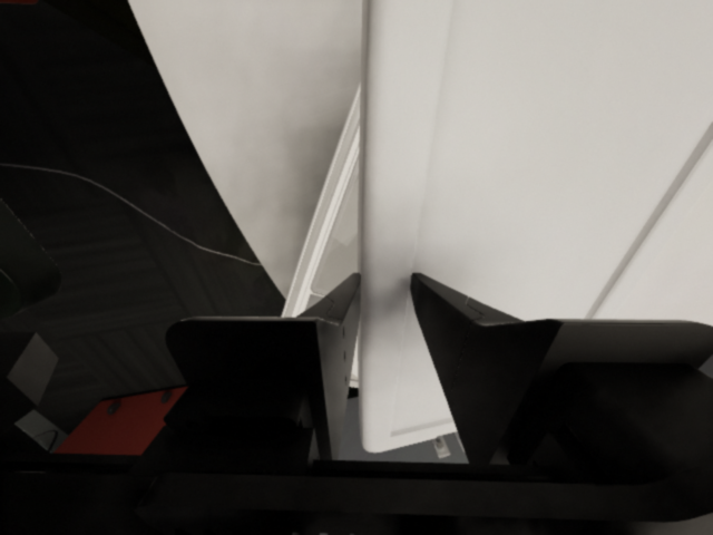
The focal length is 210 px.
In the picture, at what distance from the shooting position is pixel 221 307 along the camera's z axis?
107.0cm

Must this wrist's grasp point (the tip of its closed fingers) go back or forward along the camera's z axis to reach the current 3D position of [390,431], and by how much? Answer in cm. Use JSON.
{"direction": "forward", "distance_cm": 6.4}

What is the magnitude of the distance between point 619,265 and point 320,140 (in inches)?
9.93

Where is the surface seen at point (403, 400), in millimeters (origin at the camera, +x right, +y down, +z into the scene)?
(38, 106, 164)

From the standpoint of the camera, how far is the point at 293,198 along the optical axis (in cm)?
21.8

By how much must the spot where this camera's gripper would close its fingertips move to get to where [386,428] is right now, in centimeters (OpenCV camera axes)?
(1.1, 12.5, 6.0)

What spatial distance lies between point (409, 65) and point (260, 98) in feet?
0.563

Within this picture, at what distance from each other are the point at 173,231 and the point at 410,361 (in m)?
1.123

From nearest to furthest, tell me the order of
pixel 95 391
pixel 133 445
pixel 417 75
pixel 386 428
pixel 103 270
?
pixel 417 75 < pixel 386 428 < pixel 103 270 < pixel 133 445 < pixel 95 391

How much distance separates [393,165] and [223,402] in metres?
0.086

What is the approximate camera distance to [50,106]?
67.4 cm

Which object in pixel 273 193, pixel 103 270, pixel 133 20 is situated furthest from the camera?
pixel 103 270

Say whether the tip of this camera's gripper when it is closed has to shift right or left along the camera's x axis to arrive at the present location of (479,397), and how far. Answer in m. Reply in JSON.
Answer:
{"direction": "right", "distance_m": 0.020}

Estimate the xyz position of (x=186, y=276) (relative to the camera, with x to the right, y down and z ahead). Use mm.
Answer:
(-805, 45, 977)

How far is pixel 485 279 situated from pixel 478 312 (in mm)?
71

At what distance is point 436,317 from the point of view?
0.079 metres

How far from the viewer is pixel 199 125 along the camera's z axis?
18.1 cm

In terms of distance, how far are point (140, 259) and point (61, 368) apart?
845mm

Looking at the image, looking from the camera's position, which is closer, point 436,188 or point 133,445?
point 436,188

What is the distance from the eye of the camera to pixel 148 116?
718 millimetres

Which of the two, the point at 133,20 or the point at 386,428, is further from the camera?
the point at 133,20

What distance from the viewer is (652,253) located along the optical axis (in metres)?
0.136

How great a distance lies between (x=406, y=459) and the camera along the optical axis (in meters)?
1.077

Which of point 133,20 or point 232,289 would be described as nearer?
point 133,20

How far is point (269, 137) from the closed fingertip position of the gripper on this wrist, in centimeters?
17.9

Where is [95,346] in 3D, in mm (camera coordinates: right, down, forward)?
(-1344, 404, 1061)

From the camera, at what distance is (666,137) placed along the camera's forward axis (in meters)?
0.102
